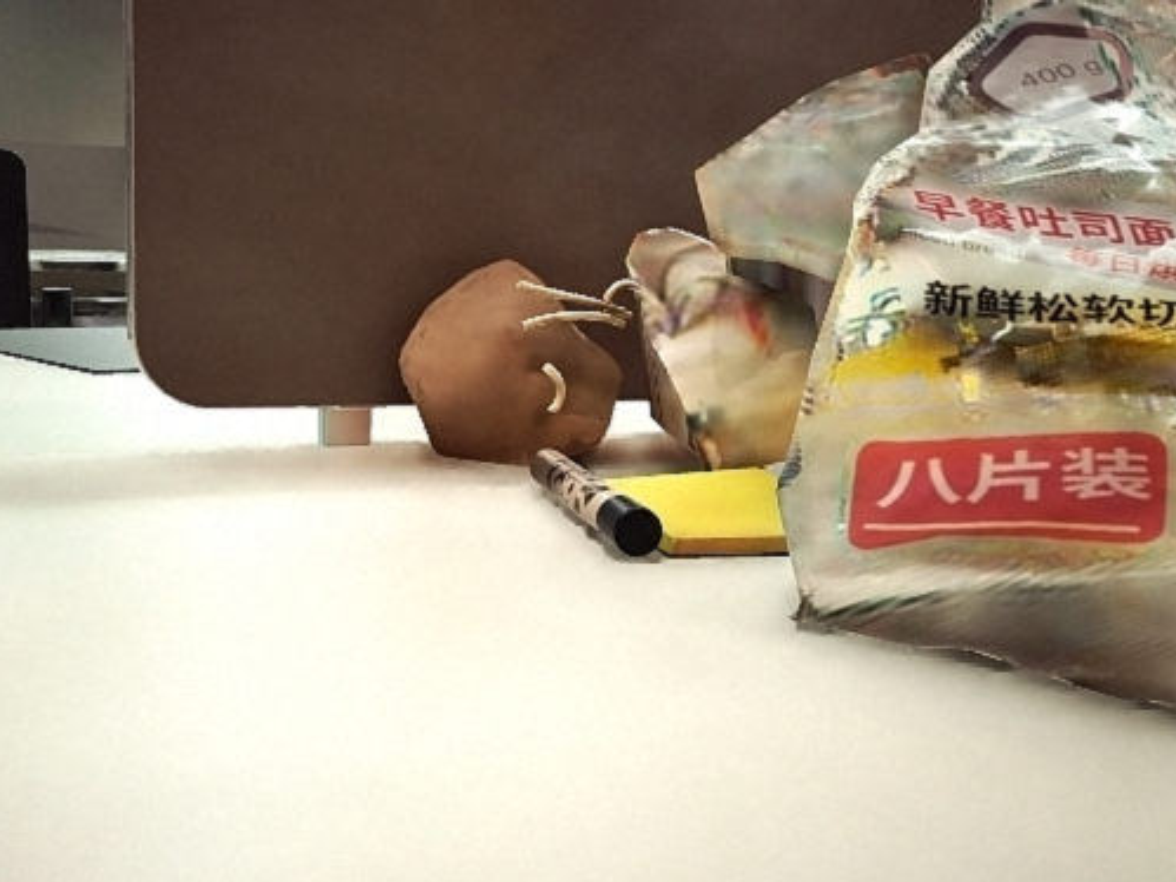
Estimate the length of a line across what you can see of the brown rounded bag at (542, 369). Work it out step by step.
Real span ≈ 10.1 cm
Edge pixels: (403, 345), (619, 383)
Apparent span = sqrt((619 - 403)^2 + (383 - 345)^2) = 219 px
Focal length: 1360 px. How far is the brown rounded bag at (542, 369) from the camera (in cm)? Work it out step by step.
Distance = focal length * real span / apparent span = 1360 * 10.1 / 219 = 62.7 cm
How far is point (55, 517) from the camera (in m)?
0.470
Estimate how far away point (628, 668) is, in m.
0.324
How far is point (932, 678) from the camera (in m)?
0.324
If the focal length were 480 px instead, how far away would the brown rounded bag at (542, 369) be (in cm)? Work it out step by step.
Distance = focal length * real span / apparent span = 480 * 10.1 / 219 = 22.1 cm
